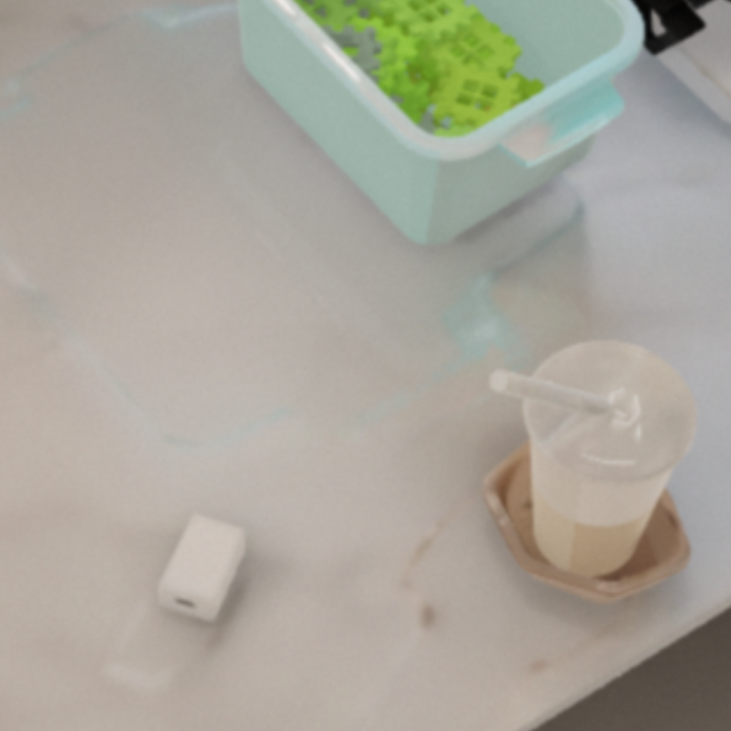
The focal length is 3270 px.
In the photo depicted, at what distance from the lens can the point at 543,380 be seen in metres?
1.812

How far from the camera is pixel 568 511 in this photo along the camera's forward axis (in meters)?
1.823

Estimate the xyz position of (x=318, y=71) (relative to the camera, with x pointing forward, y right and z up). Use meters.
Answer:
(1.997, -0.028, 0.180)

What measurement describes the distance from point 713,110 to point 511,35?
139 mm

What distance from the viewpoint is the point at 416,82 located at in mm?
2059

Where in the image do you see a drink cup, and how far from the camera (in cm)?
[648,425], 179.8 cm

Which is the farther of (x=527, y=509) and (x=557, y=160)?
(x=557, y=160)

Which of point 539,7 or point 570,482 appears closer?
point 570,482

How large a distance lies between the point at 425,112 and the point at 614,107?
142mm

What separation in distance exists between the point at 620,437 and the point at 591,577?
0.332 ft

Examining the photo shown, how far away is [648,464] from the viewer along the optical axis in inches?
70.22

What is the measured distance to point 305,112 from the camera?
2049 mm

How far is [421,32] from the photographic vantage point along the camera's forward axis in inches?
81.14

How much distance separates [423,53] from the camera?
2.065 m

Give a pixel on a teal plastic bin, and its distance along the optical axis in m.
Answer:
(409, 178), 1.970 m

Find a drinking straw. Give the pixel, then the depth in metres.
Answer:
(518,382), 1.722 metres

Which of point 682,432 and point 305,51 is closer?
point 682,432

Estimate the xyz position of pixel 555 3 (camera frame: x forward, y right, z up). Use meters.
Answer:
(2.039, 0.118, 0.226)

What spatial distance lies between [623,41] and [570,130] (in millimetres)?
72

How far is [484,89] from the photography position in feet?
6.725
